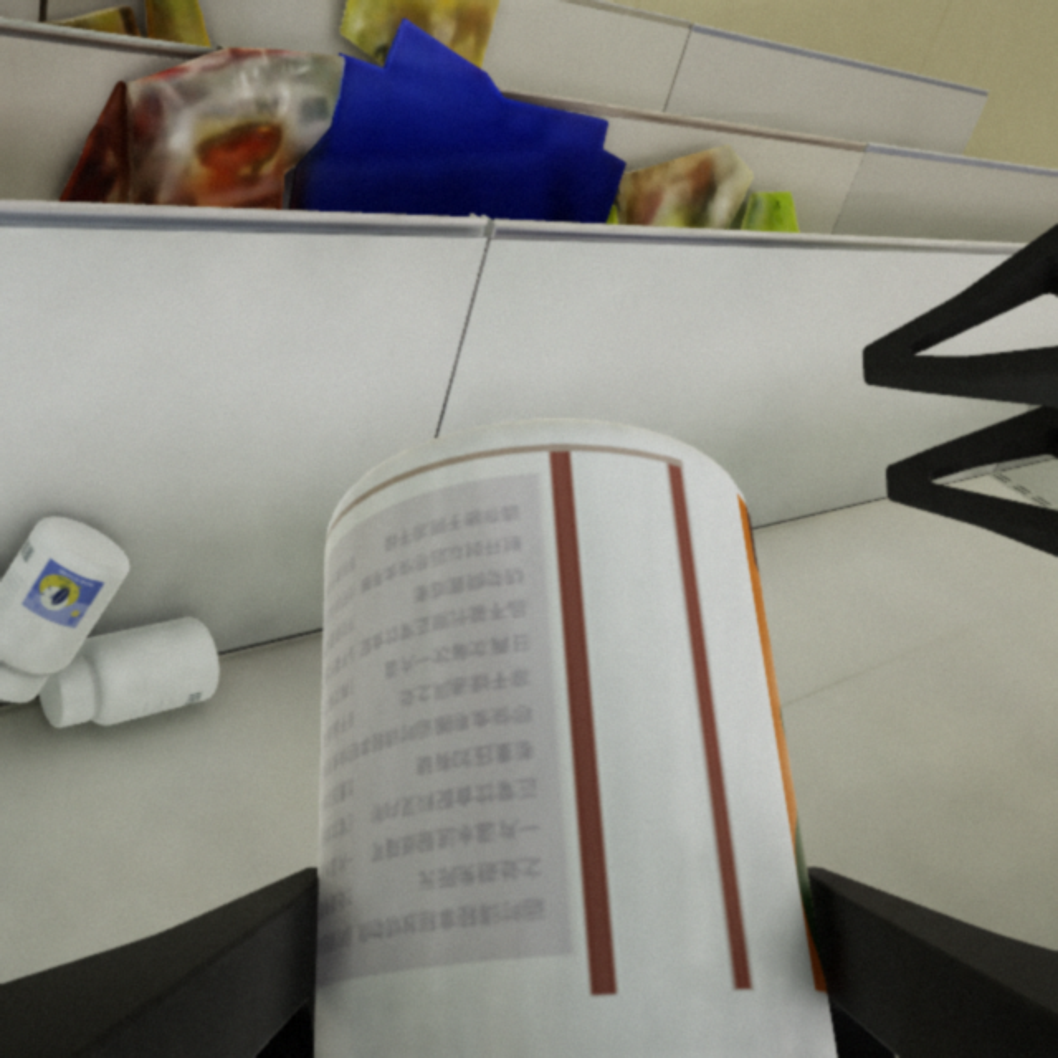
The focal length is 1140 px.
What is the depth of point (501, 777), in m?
0.093
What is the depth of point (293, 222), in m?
0.583
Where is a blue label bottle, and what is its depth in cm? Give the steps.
Pixel: (35, 625)
Endpoints: (6, 666), (94, 529)
Apparent size = √((94 - 6)² + (666 - 529)²) = 163 px
Physical size ≈ 8.0 cm
Depth = focal length × physical size / apparent size = 1140 × 8.0 / 163 = 56.0 cm
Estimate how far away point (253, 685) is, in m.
0.701
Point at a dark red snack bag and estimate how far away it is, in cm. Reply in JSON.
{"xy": [108, 167], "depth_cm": 82.9}
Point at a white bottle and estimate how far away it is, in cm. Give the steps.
Pixel: (174, 680)
Endpoints: (92, 682), (217, 655)
Apparent size = √((217 - 92)² + (682 - 655)²) = 128 px
Physical size ≈ 6.9 cm
Depth = focal length × physical size / apparent size = 1140 × 6.9 / 128 = 61.5 cm
